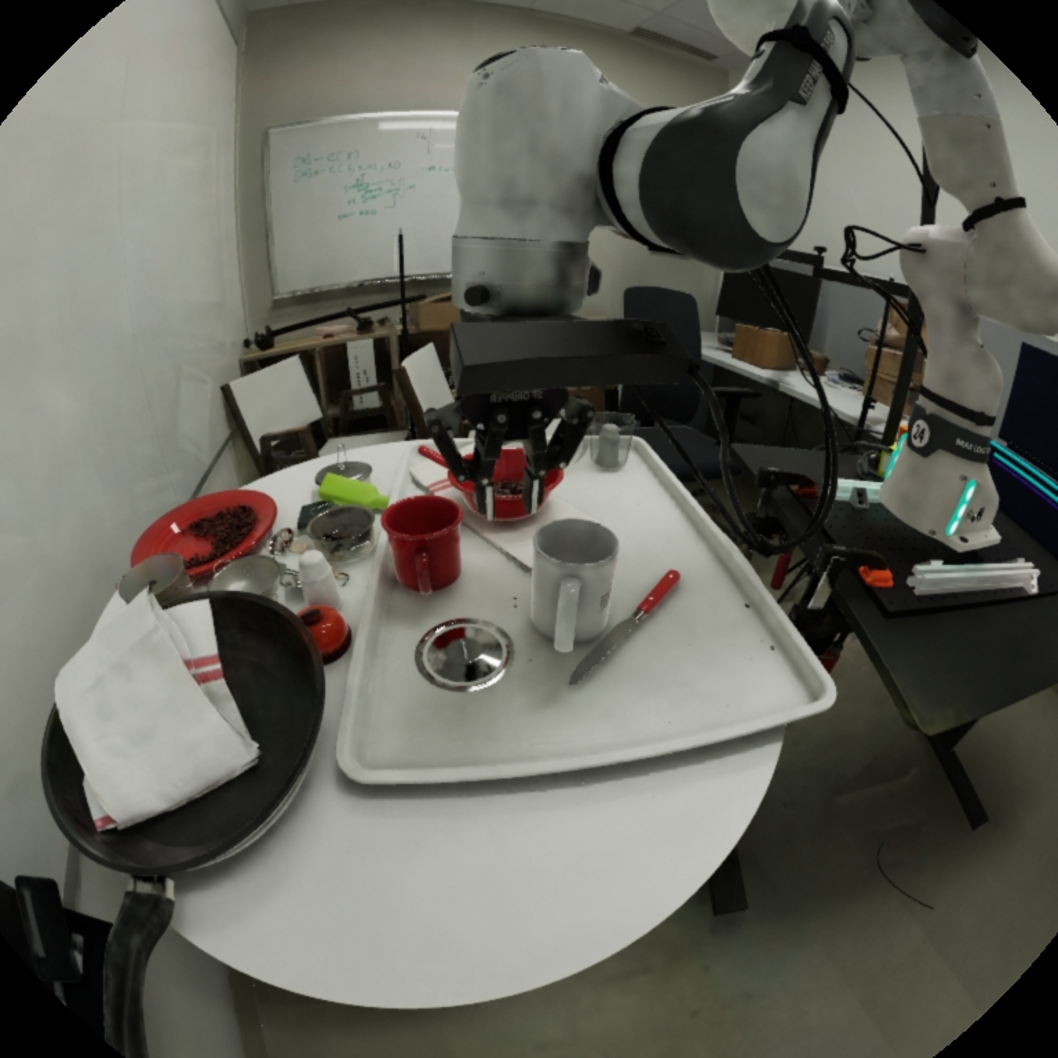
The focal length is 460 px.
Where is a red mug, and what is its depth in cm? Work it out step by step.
Pixel: (418, 533)
Opposite edges: (415, 495), (442, 589)
Size in the image = √((442 - 415)² + (589 - 495)²) = 98 px
Actual size ≈ 11.6 cm
Depth = focal length × actual size / size in the image = 460 × 11.6 / 98 = 54.4 cm
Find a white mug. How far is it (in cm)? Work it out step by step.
Pixel: (568, 572)
Opposite edges: (531, 583), (612, 586)
Size in the image = √((612 - 531)² + (586 - 583)²) = 81 px
Actual size ≈ 7.7 cm
Depth = focal length × actual size / size in the image = 460 × 7.7 / 81 = 43.7 cm
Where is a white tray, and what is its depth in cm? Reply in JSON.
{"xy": [638, 712], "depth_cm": 37.3}
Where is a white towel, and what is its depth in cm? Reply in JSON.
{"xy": [163, 722], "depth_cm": 26.6}
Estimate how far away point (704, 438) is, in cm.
189.9
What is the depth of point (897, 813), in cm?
78.8
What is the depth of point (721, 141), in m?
0.143
